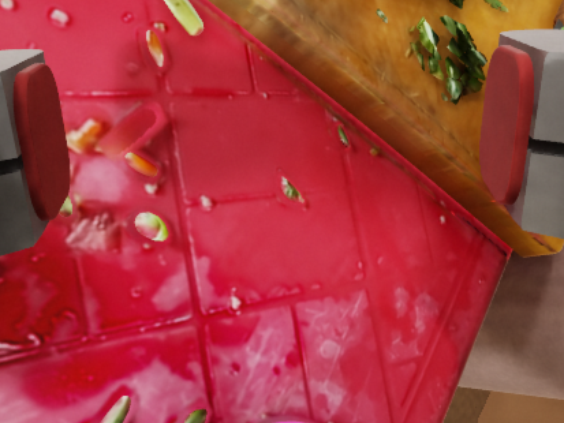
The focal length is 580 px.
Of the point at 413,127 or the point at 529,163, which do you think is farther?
the point at 413,127

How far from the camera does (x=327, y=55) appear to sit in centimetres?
28.3

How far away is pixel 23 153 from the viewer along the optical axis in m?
0.11

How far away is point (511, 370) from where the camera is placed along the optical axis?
52.9 centimetres

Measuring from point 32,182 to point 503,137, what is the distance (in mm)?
95

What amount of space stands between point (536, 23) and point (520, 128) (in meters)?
0.30

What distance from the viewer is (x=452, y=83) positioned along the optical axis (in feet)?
1.03

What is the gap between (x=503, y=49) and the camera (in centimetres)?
12.4

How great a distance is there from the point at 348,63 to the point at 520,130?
184mm

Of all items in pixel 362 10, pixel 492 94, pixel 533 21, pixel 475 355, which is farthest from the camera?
pixel 475 355

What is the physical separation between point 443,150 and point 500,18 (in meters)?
0.10

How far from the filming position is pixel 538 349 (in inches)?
19.42

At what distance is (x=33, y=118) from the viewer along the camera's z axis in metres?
0.11

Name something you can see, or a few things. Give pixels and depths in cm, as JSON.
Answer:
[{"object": "vegetable scrap", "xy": [197, 418], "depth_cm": 24.3}]

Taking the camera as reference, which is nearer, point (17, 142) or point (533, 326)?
point (17, 142)

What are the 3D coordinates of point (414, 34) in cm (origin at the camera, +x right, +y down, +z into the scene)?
(7.0, -9.3, 31.2)

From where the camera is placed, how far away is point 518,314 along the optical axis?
0.51m

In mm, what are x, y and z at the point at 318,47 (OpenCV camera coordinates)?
(18, -79, 281)
